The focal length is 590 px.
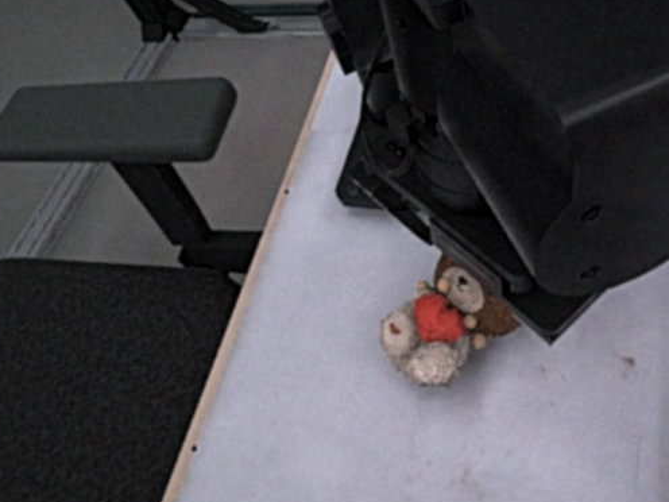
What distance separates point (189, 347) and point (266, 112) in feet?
2.99

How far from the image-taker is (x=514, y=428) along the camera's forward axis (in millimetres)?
343

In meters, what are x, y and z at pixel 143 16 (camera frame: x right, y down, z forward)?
(-0.532, -0.657, 1.667)

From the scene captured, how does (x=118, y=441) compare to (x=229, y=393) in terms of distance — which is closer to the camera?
(x=229, y=393)

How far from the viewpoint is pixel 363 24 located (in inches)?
13.36

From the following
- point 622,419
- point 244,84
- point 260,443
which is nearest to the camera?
point 622,419

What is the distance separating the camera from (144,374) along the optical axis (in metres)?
0.68

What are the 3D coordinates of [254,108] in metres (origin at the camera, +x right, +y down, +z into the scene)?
(-0.200, -0.359, 1.491)

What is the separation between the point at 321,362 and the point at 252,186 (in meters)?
1.00

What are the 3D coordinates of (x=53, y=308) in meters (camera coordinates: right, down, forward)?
(-0.340, 0.067, 0.767)

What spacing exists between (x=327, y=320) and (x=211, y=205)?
1.01 metres

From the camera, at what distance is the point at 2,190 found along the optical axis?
1.63 meters

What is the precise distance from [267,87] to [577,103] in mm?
1482

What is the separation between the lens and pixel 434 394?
367mm

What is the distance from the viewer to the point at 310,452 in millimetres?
376

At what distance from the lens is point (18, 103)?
0.61 metres

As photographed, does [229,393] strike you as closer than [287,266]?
Yes

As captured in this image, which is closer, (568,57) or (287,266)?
(568,57)

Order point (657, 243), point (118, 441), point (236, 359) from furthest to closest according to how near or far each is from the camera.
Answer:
1. point (118, 441)
2. point (236, 359)
3. point (657, 243)

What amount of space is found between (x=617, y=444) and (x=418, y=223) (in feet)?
0.53

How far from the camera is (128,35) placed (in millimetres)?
1824

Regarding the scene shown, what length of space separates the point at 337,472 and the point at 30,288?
1.918 ft

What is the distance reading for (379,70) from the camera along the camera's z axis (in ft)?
1.32
